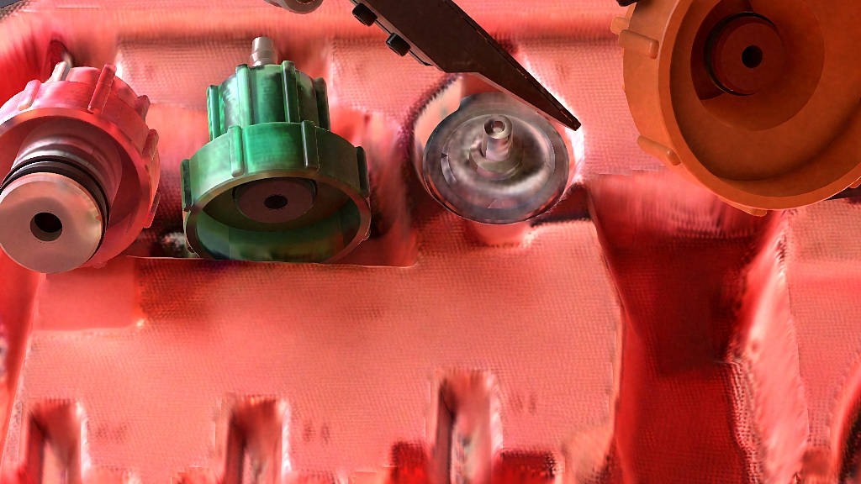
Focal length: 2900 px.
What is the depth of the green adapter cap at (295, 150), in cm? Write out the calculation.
True size ~ 4.7 cm
Endpoints: (197, 150), (364, 150)
Apparent size = 364 - 197 = 167 px
Distance = focal length * true size / apparent size = 2900 * 4.7 / 167 = 81.6 cm
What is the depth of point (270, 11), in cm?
84.7
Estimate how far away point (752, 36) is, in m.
0.625
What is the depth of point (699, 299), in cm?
84.5
